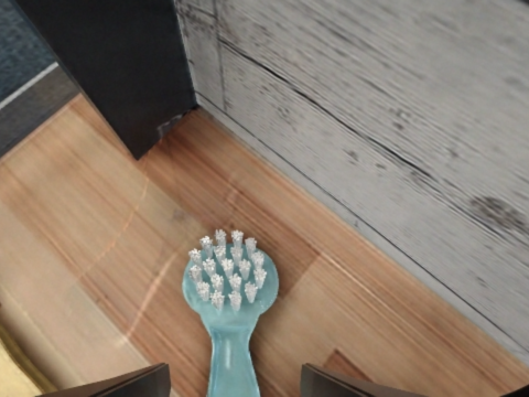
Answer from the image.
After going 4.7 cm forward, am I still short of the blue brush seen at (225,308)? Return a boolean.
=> false
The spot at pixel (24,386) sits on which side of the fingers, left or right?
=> left
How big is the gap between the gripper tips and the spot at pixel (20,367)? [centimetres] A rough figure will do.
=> approximately 9 cm
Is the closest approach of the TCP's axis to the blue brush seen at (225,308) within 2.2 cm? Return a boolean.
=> true
